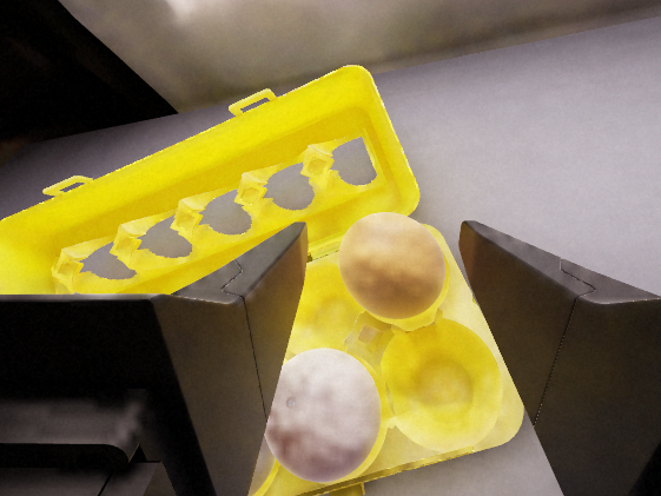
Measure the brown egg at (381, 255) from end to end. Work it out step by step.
True size ≈ 4.4 cm
Edge pixels: (352, 226), (431, 305)
Apparent size = √((431 - 352)² + (305 - 226)²) = 112 px
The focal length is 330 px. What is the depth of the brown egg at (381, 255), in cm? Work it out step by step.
Distance = focal length × true size / apparent size = 330 × 4.4 / 112 = 13.0 cm
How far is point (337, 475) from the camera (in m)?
0.105
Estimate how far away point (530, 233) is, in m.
0.170
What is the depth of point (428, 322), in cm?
15.1
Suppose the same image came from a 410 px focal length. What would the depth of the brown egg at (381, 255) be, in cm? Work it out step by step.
Distance = focal length × true size / apparent size = 410 × 4.4 / 112 = 16.1 cm
